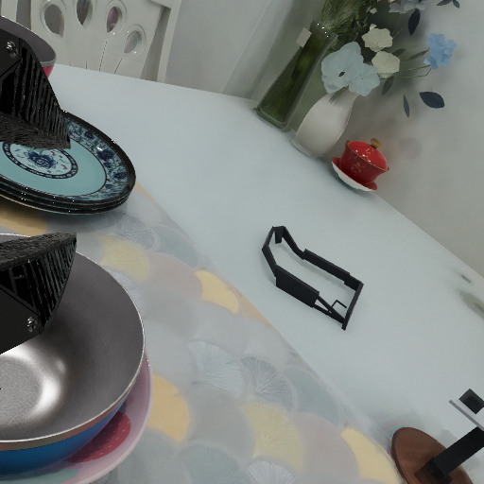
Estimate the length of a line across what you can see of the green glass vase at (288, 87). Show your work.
Real size ~ 22.6 cm
Endpoints: (267, 123), (325, 27)
Size in pixels = sqrt((325 - 267)**2 + (123 - 27)**2) = 112 px
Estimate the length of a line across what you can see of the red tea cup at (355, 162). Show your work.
Real size ~ 8.9 cm
Endpoints: (342, 153), (377, 177)
Size in pixels = sqrt((377 - 342)**2 + (177 - 153)**2) = 42 px
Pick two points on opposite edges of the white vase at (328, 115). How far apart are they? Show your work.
Real size ~ 14.3 cm
Endpoints: (308, 151), (343, 91)
Size in pixels = sqrt((343 - 308)**2 + (151 - 91)**2) = 69 px
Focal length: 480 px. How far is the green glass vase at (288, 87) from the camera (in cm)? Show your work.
Depth = focal length * real size / size in pixels = 480 * 22.6 / 112 = 96.9 cm
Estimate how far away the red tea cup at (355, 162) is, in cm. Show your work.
Depth = focal length * real size / size in pixels = 480 * 8.9 / 42 = 101.7 cm
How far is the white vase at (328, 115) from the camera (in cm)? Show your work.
Depth = focal length * real size / size in pixels = 480 * 14.3 / 69 = 99.5 cm
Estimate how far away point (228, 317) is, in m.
0.44
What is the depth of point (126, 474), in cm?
27.6
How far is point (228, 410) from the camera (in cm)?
35.3
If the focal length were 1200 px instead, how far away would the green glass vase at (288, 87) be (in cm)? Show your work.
Depth = focal length * real size / size in pixels = 1200 * 22.6 / 112 = 242.1 cm
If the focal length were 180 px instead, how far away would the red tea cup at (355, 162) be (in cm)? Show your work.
Depth = focal length * real size / size in pixels = 180 * 8.9 / 42 = 38.1 cm
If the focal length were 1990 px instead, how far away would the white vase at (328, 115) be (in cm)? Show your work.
Depth = focal length * real size / size in pixels = 1990 * 14.3 / 69 = 412.4 cm
